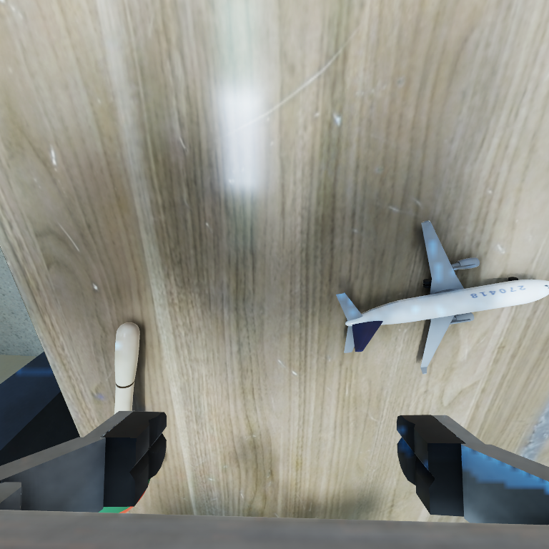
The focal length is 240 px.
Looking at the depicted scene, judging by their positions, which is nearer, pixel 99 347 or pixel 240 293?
pixel 240 293

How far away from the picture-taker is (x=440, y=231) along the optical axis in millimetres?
168

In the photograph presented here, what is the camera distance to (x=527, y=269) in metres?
0.177

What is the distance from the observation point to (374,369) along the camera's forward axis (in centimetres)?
21.5

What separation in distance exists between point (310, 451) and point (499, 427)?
18.6 cm

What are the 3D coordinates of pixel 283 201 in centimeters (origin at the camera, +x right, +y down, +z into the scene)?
(0.6, -4.9, 16.3)

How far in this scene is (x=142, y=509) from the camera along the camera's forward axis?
1.022ft

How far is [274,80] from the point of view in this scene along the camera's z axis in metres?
0.138

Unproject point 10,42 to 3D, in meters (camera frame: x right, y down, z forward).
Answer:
(-0.146, -0.128, 0.135)

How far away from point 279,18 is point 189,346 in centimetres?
22.6

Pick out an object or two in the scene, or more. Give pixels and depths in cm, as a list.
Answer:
- toy plane (446, 304): 16.2 cm

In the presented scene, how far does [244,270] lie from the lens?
7.20 inches

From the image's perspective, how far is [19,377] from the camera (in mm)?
525

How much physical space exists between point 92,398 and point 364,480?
0.303 metres

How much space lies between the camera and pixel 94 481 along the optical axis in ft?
0.206

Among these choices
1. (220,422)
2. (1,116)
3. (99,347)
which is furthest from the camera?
(220,422)

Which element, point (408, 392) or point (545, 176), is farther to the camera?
point (408, 392)

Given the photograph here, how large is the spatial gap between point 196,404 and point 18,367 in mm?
1648
